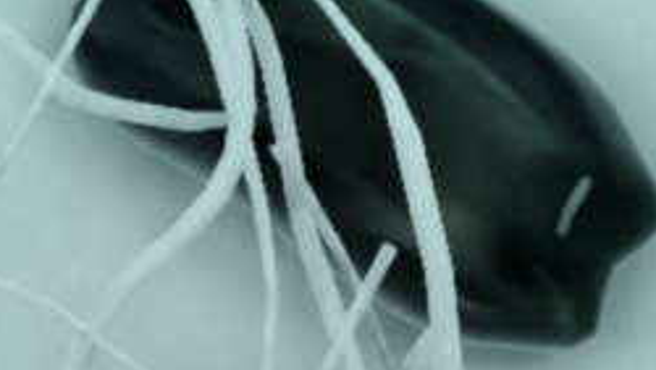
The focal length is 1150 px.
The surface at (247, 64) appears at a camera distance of 126 mm.
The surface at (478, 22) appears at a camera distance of 201 mm.
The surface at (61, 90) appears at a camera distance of 138 mm.
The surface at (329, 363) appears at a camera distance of 125 mm.
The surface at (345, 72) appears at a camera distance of 195 mm.
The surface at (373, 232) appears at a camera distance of 197 mm.
